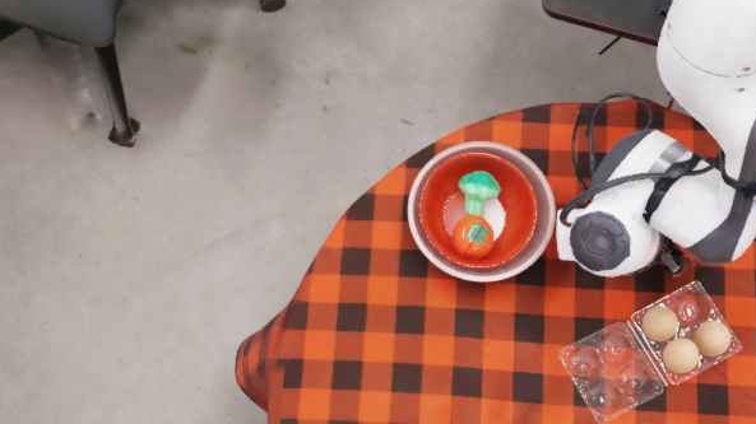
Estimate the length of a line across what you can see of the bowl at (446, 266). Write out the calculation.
Real size: about 20.0 cm
Edges: (407, 211), (555, 211)
Size in pixels = 555 - 407 = 148 px
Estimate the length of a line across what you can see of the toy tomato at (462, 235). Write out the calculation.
Real size: about 5.4 cm
Edges: (455, 248), (474, 215)
Size in pixels = sqrt((474 - 455)^2 + (248 - 215)^2) = 38 px
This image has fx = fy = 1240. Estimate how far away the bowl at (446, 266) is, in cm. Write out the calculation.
Distance from the camera = focal length * real size / size in pixels = 1240 * 20.0 / 148 = 167.6 cm
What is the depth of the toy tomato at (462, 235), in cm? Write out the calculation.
Distance from the camera = focal length * real size / size in pixels = 1240 * 5.4 / 38 = 176.2 cm
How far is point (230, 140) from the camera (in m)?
2.646
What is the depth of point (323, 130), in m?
2.638
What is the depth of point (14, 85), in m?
2.737
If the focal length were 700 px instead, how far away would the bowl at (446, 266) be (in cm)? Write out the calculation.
Distance from the camera = focal length * real size / size in pixels = 700 * 20.0 / 148 = 94.6 cm
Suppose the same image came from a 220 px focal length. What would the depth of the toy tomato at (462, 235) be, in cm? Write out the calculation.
Distance from the camera = focal length * real size / size in pixels = 220 * 5.4 / 38 = 31.3 cm
